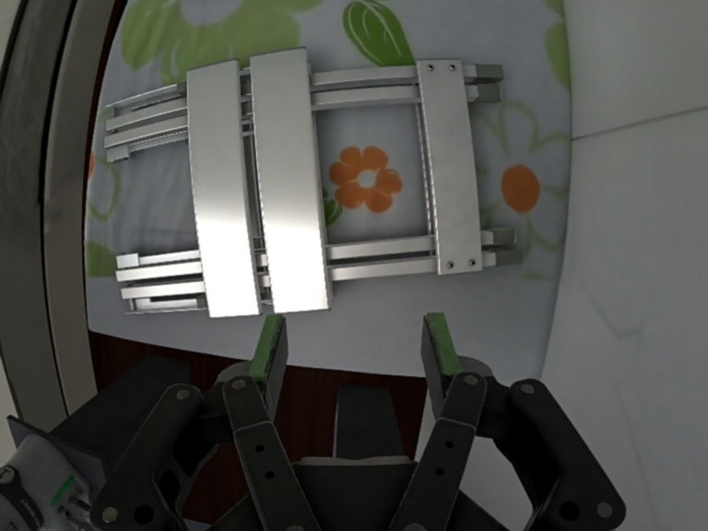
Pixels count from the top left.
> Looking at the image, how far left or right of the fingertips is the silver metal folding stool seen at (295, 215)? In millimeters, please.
That's 53 mm left.
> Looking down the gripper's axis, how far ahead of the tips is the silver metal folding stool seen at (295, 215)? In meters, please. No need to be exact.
0.18 m.
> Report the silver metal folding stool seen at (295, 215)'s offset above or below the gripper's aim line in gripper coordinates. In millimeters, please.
Move the gripper 12 mm down.
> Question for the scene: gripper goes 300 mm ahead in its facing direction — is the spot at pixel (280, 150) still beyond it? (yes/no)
no
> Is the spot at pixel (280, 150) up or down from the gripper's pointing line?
You'd move up.
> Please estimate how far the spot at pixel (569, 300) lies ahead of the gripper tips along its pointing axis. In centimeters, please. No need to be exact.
17 cm along the approach axis.
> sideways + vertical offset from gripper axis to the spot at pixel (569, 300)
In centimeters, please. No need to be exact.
The gripper should go 24 cm right and 10 cm down.
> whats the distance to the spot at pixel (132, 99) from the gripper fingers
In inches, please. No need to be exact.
Distance is 14 in.
